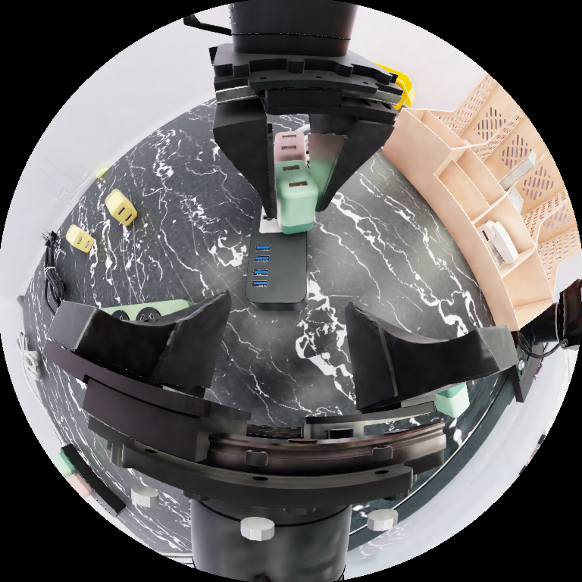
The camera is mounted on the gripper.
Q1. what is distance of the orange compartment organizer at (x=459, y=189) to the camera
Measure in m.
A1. About 0.180 m

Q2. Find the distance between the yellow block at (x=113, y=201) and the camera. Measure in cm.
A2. About 17.4 cm

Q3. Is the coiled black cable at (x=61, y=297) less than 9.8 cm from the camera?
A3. No

